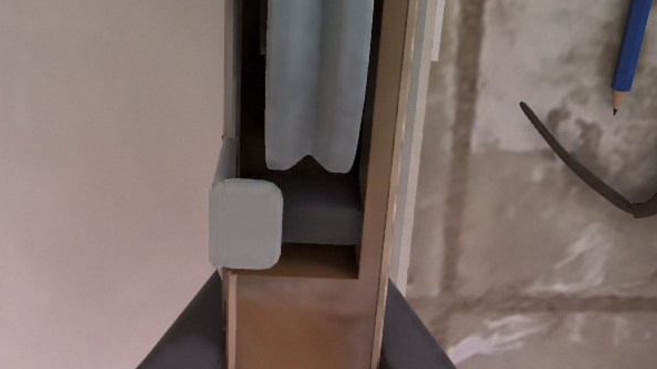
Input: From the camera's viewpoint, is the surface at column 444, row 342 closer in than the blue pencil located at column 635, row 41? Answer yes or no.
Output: no
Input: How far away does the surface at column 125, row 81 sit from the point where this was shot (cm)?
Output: 24.0
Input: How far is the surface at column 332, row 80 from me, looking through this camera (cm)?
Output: 6.2
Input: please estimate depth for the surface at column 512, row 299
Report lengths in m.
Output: 0.370
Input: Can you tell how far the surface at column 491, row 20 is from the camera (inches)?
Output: 12.3
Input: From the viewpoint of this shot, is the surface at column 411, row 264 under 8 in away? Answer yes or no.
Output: no
